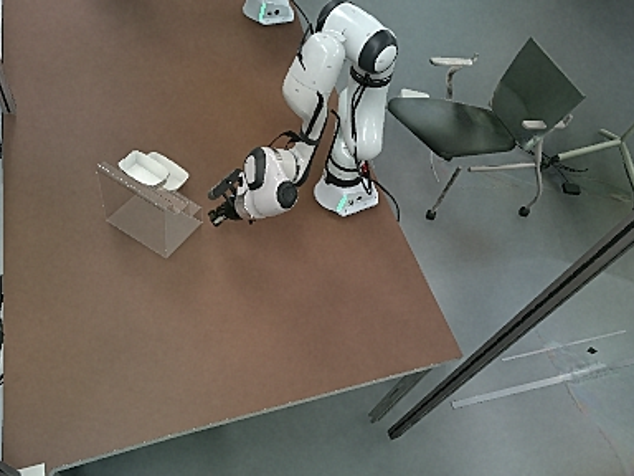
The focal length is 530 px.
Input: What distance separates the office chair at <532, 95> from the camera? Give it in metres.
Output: Around 2.46 m.
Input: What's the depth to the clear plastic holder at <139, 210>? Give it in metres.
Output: Around 1.44 m.
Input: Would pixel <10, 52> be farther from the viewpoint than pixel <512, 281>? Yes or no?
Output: No.
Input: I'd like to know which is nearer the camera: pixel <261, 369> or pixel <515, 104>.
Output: Pixel <261, 369>.
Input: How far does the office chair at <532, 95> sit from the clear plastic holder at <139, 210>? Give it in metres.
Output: Around 1.91 m.
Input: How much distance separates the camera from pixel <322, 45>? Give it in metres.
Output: Around 1.17 m.
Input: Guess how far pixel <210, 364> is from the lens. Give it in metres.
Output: Around 1.41 m.
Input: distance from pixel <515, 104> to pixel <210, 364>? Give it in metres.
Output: Around 1.96 m.
